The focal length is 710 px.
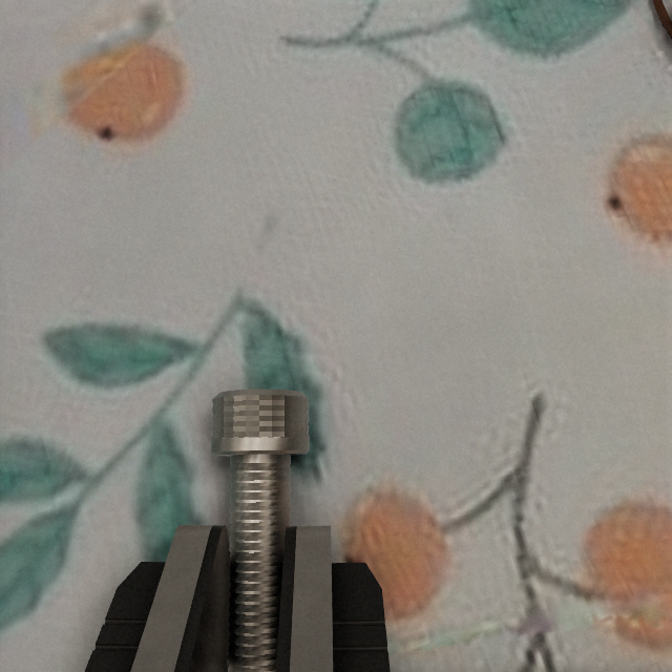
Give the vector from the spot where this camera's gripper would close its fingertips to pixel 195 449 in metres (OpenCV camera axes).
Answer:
(-0.012, -0.020, 0.018)

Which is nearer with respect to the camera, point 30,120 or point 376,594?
point 376,594

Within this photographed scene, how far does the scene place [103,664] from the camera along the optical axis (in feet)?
0.286

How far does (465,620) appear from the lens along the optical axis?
0.379 feet

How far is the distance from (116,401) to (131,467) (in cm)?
1.2

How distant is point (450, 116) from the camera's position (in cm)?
13.9

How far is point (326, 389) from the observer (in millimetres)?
126

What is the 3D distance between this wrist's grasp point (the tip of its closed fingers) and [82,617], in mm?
32

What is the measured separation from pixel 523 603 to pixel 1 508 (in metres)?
0.088

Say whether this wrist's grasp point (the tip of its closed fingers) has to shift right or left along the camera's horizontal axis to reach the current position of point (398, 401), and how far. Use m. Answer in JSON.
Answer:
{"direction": "right", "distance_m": 0.023}

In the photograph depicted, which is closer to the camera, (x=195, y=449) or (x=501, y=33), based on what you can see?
(x=195, y=449)

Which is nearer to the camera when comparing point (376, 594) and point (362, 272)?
point (376, 594)

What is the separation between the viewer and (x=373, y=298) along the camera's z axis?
13.0 cm

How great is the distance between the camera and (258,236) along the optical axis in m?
0.133

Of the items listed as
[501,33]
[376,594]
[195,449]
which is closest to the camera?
[376,594]

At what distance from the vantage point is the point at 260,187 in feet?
0.444

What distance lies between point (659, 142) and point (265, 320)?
84 millimetres

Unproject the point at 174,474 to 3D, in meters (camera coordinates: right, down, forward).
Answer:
(-0.028, 0.024, 0.121)

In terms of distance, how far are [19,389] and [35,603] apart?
1.42 inches

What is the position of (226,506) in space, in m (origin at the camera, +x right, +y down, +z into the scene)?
(-0.019, 0.029, 0.120)

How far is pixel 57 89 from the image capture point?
141mm

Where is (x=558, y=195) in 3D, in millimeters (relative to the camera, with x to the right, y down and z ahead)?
(42, -27, 135)

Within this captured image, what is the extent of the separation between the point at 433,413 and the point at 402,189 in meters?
0.043

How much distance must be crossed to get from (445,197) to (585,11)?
51 millimetres

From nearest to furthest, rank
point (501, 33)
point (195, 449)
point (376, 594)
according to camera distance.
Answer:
point (376, 594) < point (195, 449) < point (501, 33)

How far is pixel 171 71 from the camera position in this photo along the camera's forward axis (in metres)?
0.142
